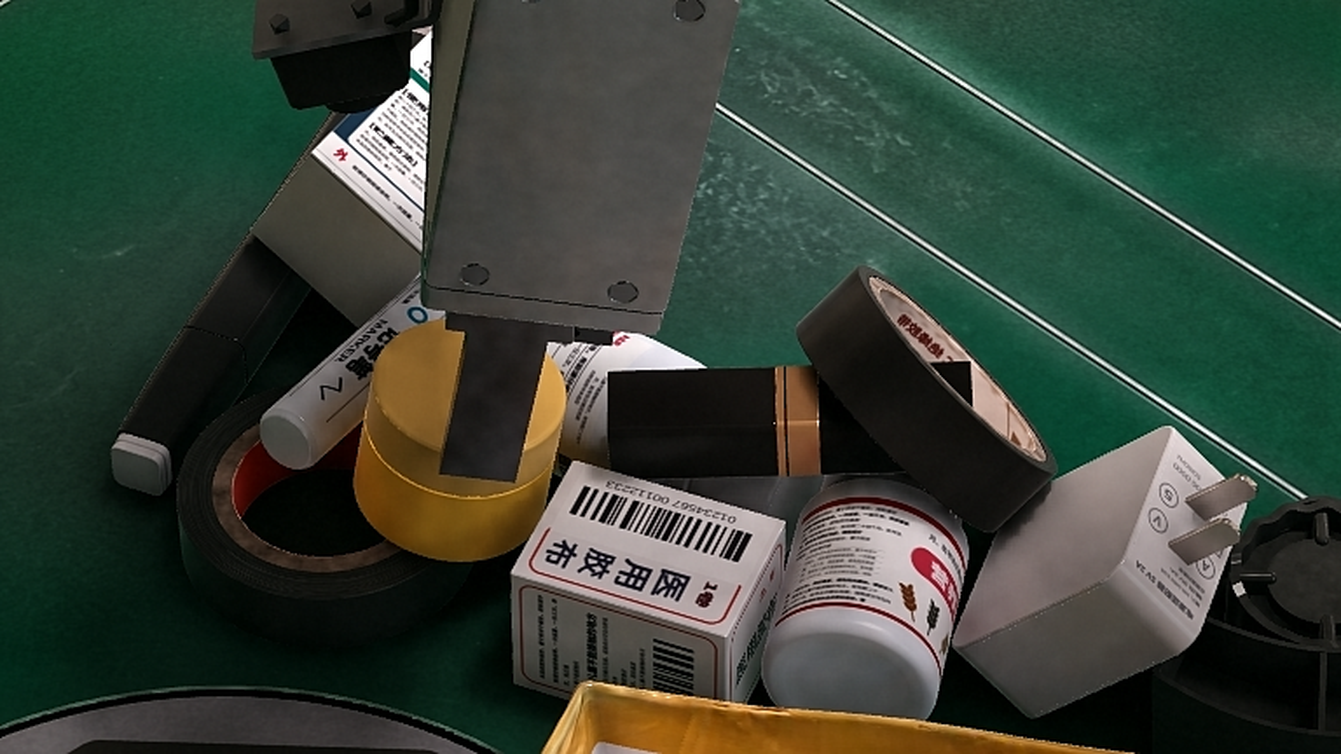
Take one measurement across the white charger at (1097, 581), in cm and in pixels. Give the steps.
Actual span ≈ 6.3 cm
Edge pixels: (998, 689), (1209, 463)
Span in pixels = √((1209 - 998)² + (689 - 463)²) = 309 px
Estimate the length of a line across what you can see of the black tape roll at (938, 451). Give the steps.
Actual span ≈ 5.9 cm
Edge pixels: (827, 295), (1024, 504)
Span in pixels = √((1024 - 827)² + (504 - 295)²) = 287 px
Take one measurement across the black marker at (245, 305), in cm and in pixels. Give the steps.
Actual span ≈ 1.9 cm
Edge pixels: (213, 283), (282, 331)
Span in pixels = √((282 - 213)² + (331 - 283)²) = 84 px
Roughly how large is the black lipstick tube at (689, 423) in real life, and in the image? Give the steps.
Actual span ≈ 4.3 cm
Edge pixels: (607, 425), (818, 420)
Span in pixels = √((818 - 607)² + (425 - 420)²) = 211 px
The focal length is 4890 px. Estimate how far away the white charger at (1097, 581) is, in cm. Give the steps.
Depth = focal length · actual span / span in pixels = 4890 · 6.3 / 309 = 99.7 cm
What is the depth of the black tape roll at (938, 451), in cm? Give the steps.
Depth = focal length · actual span / span in pixels = 4890 · 5.9 / 287 = 100.5 cm
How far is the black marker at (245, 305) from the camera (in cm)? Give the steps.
Depth = focal length · actual span / span in pixels = 4890 · 1.9 / 84 = 110.6 cm
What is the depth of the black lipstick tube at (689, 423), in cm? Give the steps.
Depth = focal length · actual span / span in pixels = 4890 · 4.3 / 211 = 99.7 cm
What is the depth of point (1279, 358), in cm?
107.4
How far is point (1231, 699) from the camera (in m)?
0.984
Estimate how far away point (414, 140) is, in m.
1.059
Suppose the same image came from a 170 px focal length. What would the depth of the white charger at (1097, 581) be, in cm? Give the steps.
Depth = focal length · actual span / span in pixels = 170 · 6.3 / 309 = 3.5 cm
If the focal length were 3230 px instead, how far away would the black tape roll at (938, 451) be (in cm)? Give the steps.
Depth = focal length · actual span / span in pixels = 3230 · 5.9 / 287 = 66.4 cm
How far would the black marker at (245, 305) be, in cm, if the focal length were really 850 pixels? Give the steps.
Depth = focal length · actual span / span in pixels = 850 · 1.9 / 84 = 19.2 cm
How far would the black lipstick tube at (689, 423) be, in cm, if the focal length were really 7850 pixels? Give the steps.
Depth = focal length · actual span / span in pixels = 7850 · 4.3 / 211 = 160.0 cm
